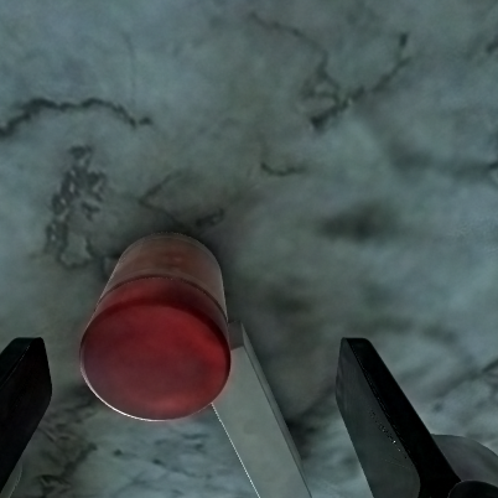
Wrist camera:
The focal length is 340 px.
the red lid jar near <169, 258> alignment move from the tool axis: 0.9 cm left; 1.8 cm up
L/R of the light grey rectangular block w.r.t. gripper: right
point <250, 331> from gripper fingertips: 6.0 cm
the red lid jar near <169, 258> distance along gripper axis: 1.8 cm
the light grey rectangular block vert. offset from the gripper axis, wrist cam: 7.5 cm down
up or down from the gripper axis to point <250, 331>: down
